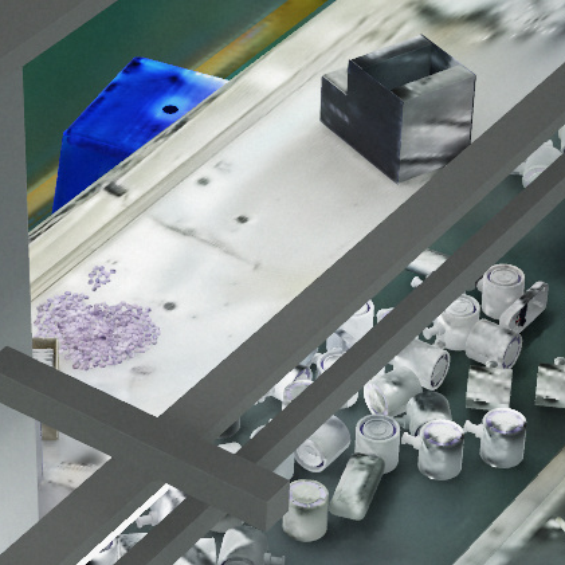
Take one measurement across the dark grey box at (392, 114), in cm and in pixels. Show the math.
Physical size ≈ 18.4 cm
Edges: (360, 154), (444, 51)
Size in the image = √((444 − 360)² + (154 − 51)²) = 133 px
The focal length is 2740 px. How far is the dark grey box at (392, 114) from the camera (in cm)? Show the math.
Depth = focal length × physical size ÷ size in the image = 2740 × 18.4 ÷ 133 = 379.1 cm
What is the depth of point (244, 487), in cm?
195.6
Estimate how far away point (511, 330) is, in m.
3.465
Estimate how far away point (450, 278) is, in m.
2.204
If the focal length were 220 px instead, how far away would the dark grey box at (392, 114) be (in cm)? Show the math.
Depth = focal length × physical size ÷ size in the image = 220 × 18.4 ÷ 133 = 30.4 cm
